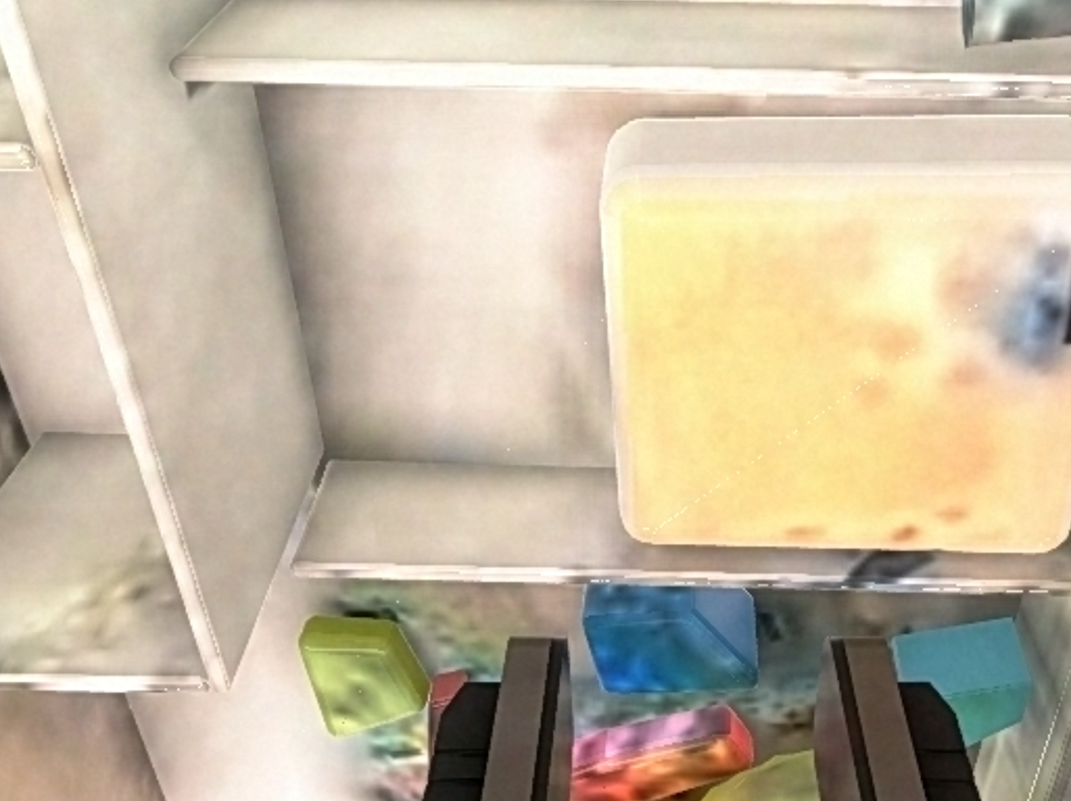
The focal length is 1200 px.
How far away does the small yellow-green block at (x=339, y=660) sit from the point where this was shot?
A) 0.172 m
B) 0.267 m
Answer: A
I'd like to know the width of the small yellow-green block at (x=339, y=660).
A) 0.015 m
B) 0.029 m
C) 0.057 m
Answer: A
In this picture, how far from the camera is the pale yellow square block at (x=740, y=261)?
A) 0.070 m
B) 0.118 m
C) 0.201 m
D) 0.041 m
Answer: B
